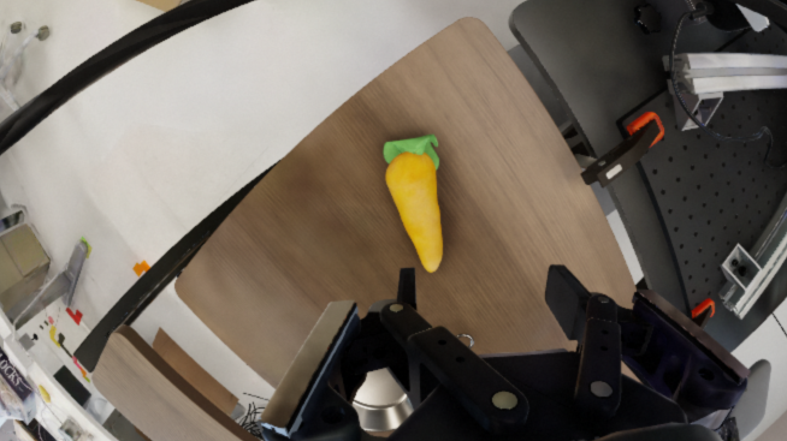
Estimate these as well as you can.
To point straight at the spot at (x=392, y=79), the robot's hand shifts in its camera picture up.
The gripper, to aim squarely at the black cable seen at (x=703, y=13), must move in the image up.
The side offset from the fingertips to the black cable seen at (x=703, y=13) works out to 18 centimetres right.
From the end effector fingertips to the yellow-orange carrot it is 13 centimetres.
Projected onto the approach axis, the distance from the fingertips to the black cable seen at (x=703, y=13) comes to 5 centimetres.
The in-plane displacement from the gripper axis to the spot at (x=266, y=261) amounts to 19 centimetres left and 6 centimetres down.
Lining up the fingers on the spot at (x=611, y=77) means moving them 15 centimetres right and 13 centimetres up.
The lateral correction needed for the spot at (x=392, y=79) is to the left.
